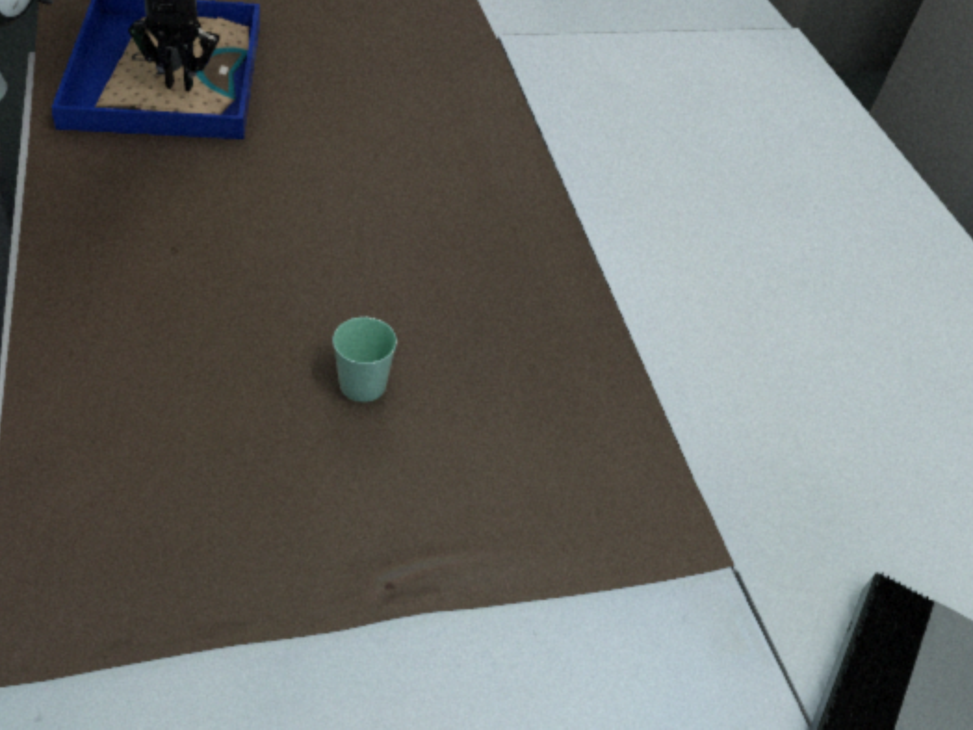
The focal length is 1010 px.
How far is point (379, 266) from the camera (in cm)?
142.5
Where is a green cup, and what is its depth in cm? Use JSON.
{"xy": [372, 342], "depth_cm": 125.7}
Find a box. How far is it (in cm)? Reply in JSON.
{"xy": [84, 93], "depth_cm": 162.3}
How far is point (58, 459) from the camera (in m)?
1.150
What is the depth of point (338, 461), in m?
1.189
